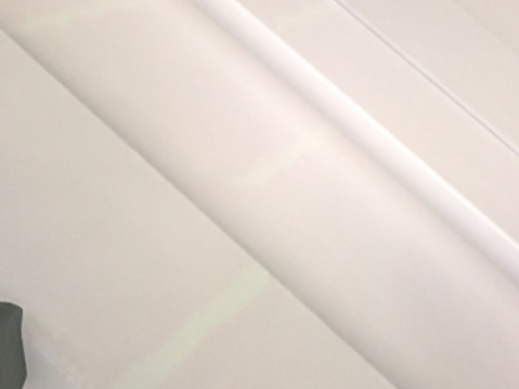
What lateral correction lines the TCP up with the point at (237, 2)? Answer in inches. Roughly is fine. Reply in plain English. In the left-right direction, the point at (237, 2) is displaced from the claw by 1 inch left.
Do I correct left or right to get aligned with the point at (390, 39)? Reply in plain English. Compared with the jaws, the point at (390, 39) is off to the right.
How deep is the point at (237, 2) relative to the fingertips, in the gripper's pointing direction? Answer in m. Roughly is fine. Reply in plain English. In the gripper's forward direction, the gap from the tips to the point at (237, 2) measures 0.11 meters.
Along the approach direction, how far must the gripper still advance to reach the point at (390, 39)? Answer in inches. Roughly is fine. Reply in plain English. The along-axis distance from the fingertips to the point at (390, 39) works out to 5 inches.
